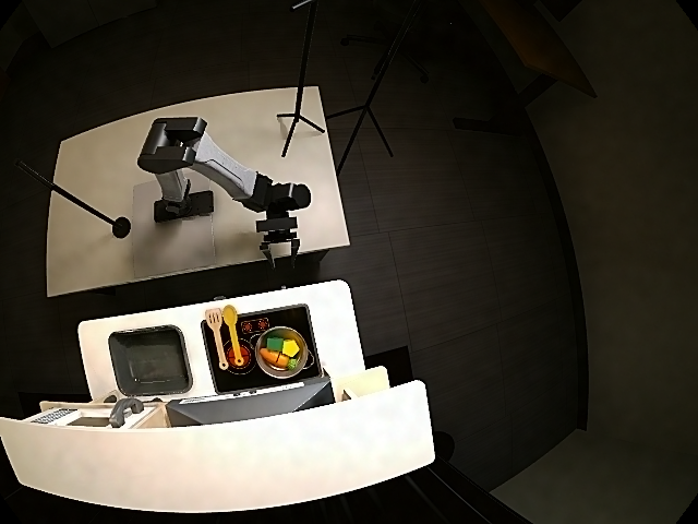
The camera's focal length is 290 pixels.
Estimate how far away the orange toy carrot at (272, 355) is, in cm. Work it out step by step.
Real size ≈ 8.9 cm
Opposite edges: (259, 351), (295, 364)
Apparent size = √((295 − 259)² + (364 − 351)²) = 38 px
Distance = focal length × real size / apparent size = 290 × 8.9 / 38 = 67.9 cm
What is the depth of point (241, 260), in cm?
80.6
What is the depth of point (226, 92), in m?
1.323
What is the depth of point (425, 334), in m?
1.356
